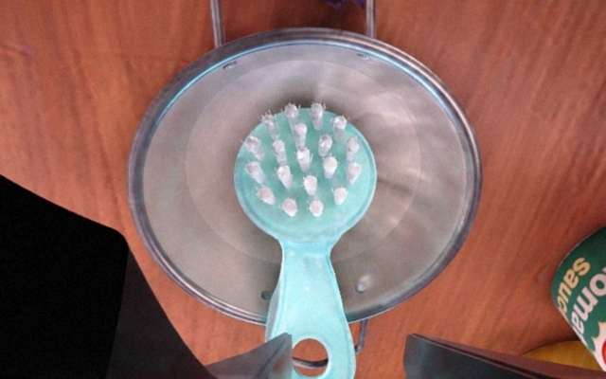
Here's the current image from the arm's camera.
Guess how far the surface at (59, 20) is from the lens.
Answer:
0.113 meters
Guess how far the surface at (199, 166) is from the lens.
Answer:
0.129 meters
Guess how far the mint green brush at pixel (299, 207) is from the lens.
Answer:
0.114 meters
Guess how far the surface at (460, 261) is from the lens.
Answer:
0.165 meters
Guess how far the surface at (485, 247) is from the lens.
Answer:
0.162 meters
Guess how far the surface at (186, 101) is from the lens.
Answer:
0.106 meters
